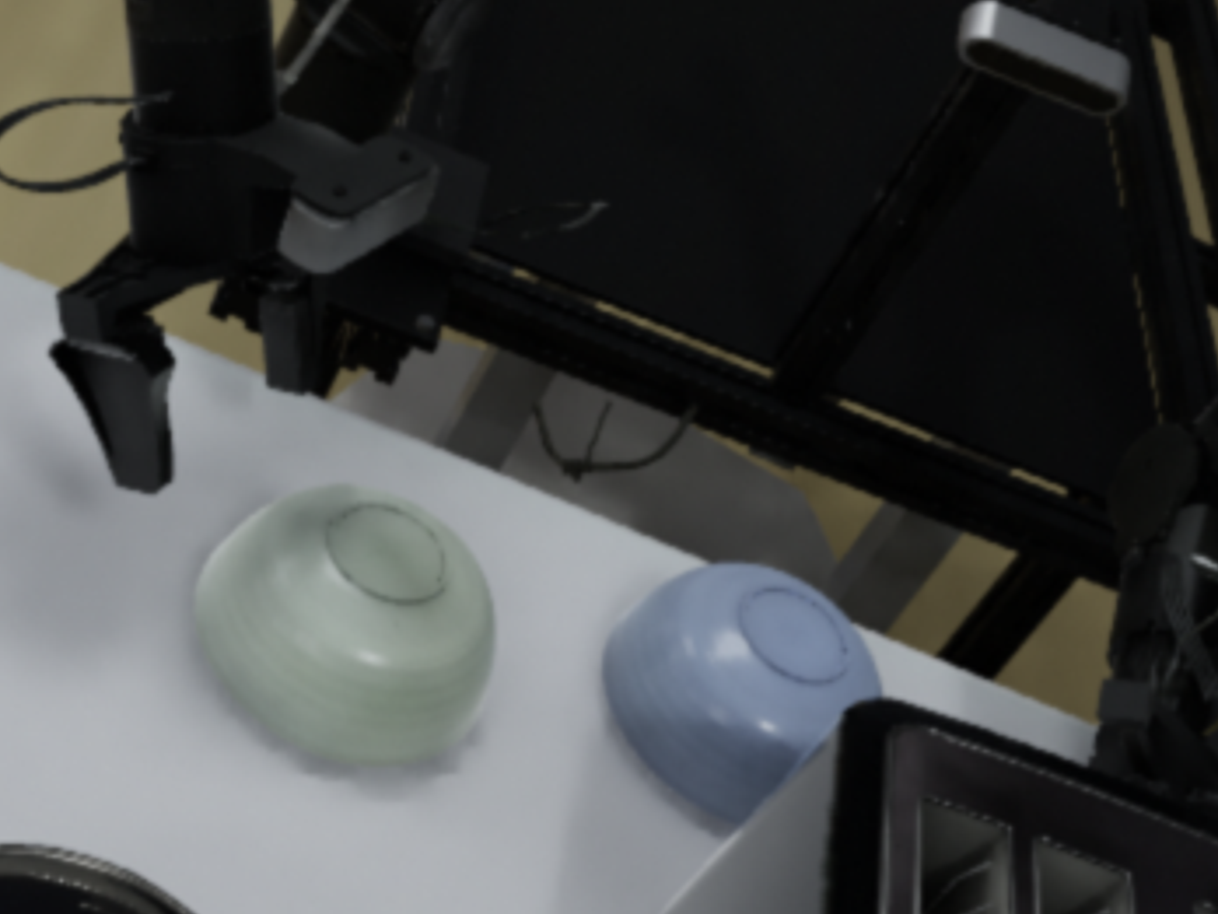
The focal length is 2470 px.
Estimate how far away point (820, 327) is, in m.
1.379
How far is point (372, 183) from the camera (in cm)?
94.6
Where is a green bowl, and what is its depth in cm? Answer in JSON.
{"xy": [365, 621], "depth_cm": 98.4}
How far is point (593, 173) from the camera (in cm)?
148.5
